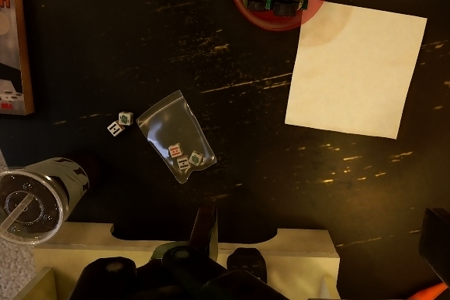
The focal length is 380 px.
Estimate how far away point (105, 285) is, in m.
0.096
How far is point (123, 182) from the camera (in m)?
0.568
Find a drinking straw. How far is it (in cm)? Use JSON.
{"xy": [20, 208], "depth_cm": 40.8}
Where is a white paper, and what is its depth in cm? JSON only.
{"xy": [337, 89], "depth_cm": 52.8}
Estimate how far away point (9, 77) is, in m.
0.495
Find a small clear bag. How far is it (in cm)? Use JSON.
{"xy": [184, 136], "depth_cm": 53.3}
